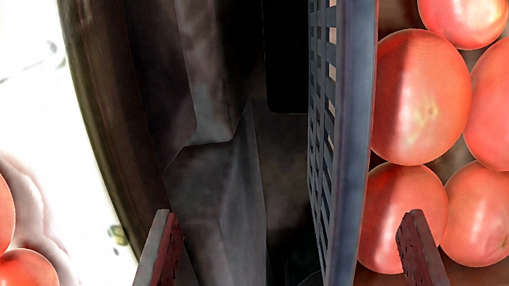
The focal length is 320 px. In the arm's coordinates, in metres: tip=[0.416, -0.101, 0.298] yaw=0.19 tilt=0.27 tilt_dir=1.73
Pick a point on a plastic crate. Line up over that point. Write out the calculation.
Plastic crate: at (344, 225)
Spot straight below the gripper: (282, 85)
Gap right in the image ≈ 0.029 m
Gap up in the image ≈ -0.021 m
Image right, in the arm's axes = (cos(yaw), sin(yaw)) = (cos(0.19), sin(0.19)) = (0.982, 0.189)
Image up, in the arm's axes = (-sin(yaw), cos(yaw)) = (-0.189, 0.982)
Move = gap right * image right + gap up * image up = 0.029 * (0.982, 0.189) + (-0.021) * (-0.189, 0.982) = (0.032, -0.015) m
Goal = tip + move = (0.416, -0.101) + (0.032, -0.015) = (0.448, -0.116) m
Length of the move = sqrt(0.032^2 + (-0.015)^2) = 0.035 m
Lined up to begin with (within 0.02 m)? 0.035 >= 0.02, so no
